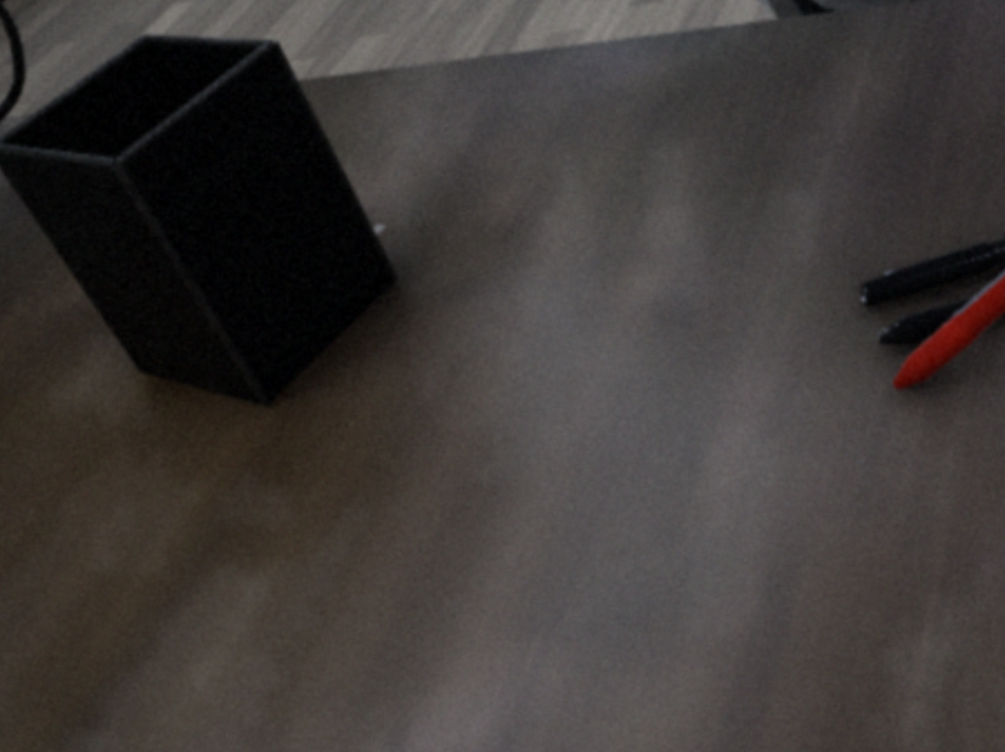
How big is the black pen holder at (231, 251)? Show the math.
True span: about 15.0 cm
Opposite edges: (107, 60), (314, 361)
Span in pixels = sqrt((314 - 107)^2 + (361 - 60)^2) = 365 px
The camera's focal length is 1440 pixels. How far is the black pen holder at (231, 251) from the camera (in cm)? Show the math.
Distance from the camera = focal length * true span / span in pixels = 1440 * 15.0 / 365 = 59.2 cm
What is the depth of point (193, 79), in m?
0.604
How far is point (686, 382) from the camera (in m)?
0.520
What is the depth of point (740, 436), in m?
0.490
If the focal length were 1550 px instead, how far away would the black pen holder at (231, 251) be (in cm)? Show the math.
Distance from the camera = focal length * true span / span in pixels = 1550 * 15.0 / 365 = 63.7 cm
